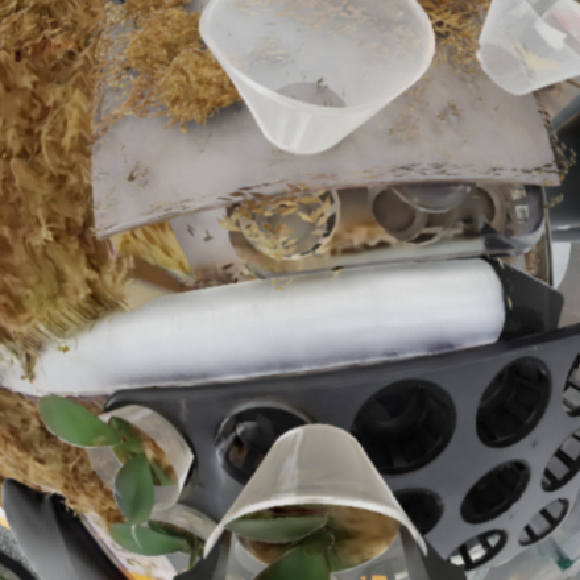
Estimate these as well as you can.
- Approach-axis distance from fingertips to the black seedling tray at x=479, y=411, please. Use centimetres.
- 11.5 cm forward.
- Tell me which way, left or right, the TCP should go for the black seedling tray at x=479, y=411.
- Looks like right.
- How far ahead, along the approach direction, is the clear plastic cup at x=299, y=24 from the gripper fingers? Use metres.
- 0.050 m.
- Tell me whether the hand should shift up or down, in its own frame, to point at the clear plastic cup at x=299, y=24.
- Go up.
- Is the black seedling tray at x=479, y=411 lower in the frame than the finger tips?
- No.
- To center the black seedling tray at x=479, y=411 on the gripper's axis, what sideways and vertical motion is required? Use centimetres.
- Go 15.2 cm right and 4.0 cm down.
